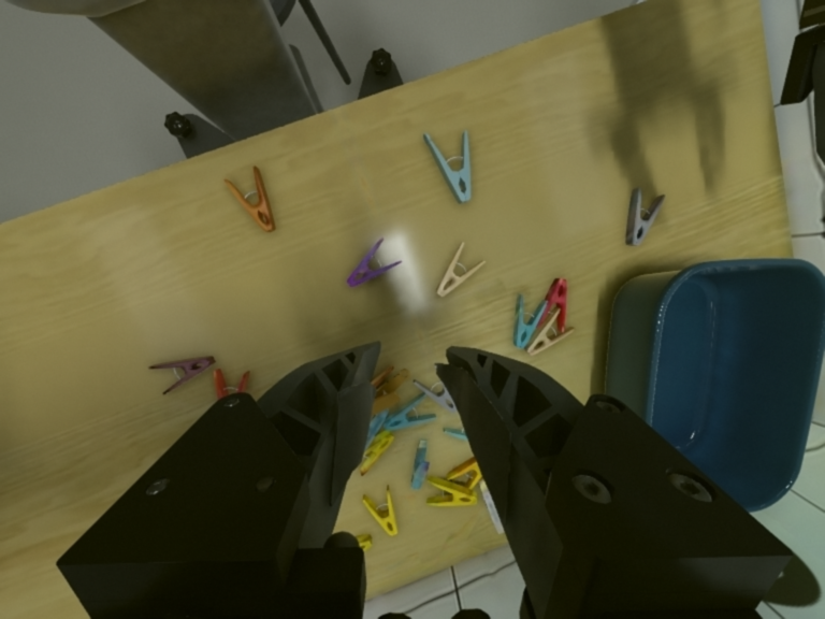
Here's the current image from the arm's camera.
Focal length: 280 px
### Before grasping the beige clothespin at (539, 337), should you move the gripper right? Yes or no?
Yes.

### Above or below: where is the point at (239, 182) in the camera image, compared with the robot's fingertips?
Above.

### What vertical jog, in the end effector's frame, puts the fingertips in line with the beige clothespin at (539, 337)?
Down by 63 mm.

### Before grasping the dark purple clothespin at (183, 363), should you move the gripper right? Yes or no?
No.

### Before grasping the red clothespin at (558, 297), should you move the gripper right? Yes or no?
Yes.

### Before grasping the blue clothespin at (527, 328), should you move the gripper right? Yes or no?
Yes.

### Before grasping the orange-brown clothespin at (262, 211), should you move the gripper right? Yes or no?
No.

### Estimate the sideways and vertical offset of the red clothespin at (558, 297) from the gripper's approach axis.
Right by 152 mm / down by 22 mm.

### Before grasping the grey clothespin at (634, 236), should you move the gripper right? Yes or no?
Yes.

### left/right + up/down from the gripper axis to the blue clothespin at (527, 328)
Right by 122 mm / down by 53 mm.

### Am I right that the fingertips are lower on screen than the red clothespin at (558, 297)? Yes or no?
Yes.

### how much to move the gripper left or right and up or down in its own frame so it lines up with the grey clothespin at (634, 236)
Right by 228 mm / up by 35 mm.

